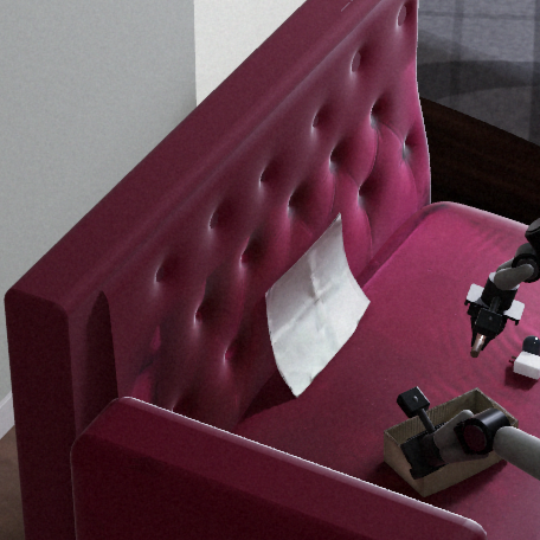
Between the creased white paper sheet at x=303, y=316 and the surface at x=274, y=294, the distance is twelve centimetres.
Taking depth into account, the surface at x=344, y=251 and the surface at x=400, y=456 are fifty-one centimetres apart.
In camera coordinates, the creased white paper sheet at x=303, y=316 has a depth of four hundred forty-one centimetres.
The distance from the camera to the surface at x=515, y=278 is four hundred twenty centimetres.
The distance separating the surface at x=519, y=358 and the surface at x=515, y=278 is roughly twenty-seven centimetres.
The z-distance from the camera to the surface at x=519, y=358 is four hundred forty-three centimetres.
